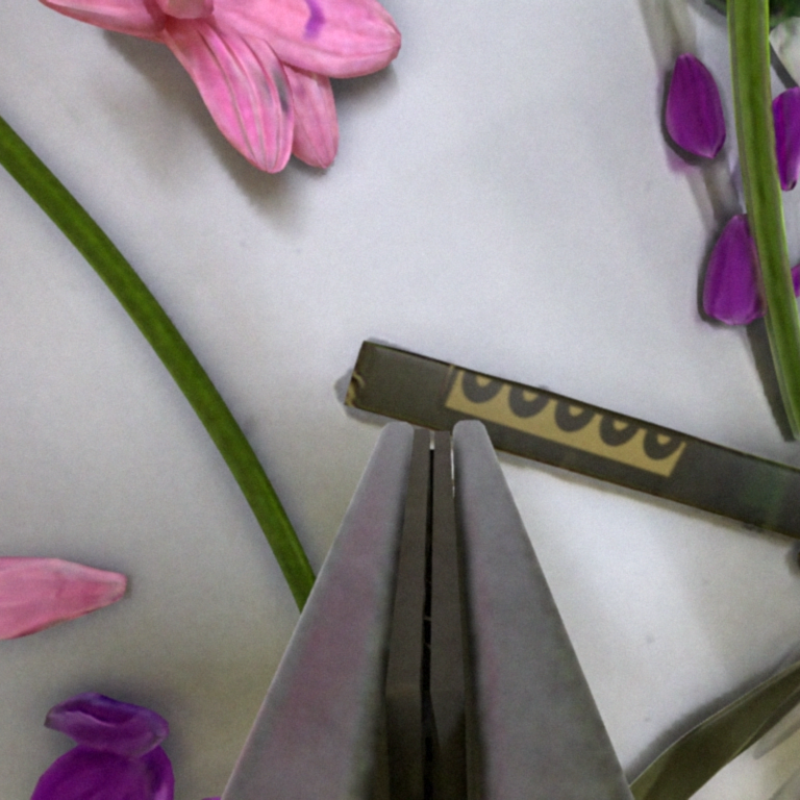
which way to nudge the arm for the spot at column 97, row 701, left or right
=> Left
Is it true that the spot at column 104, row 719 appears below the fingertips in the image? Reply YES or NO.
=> YES
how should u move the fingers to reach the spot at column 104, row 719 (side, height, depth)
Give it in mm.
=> Left by 87 millimeters, down by 86 millimeters and forward by 64 millimeters
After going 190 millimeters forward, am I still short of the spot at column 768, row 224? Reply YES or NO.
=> NO
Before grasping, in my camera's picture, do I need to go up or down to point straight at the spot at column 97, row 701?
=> Down
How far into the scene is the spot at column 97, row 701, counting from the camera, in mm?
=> 171 millimeters
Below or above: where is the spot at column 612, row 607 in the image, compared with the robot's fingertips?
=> Below
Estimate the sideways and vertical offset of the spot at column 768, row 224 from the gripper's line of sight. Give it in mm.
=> Right by 82 millimeters and up by 36 millimeters
